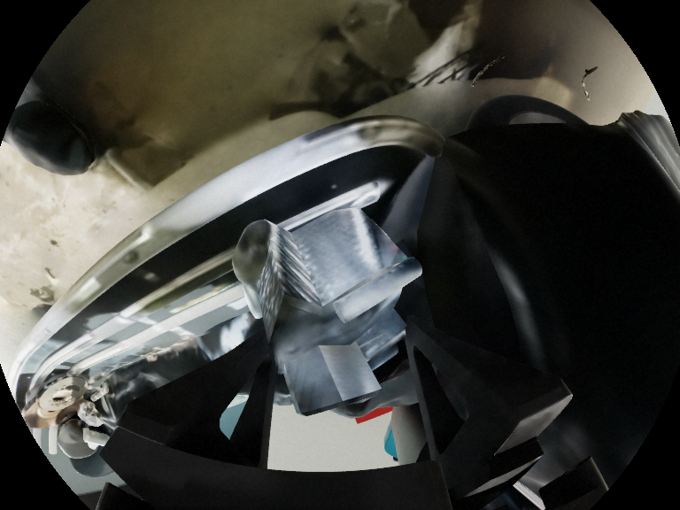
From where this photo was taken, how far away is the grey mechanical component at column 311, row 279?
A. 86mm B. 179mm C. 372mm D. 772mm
A

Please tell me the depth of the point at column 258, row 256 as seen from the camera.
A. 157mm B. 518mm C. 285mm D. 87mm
D

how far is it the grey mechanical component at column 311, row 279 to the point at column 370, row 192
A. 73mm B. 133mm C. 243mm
A

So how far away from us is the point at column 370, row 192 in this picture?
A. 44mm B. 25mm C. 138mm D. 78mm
C

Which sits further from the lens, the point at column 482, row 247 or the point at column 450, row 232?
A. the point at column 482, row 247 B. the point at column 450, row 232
B

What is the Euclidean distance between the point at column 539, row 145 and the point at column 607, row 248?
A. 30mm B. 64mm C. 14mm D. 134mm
B

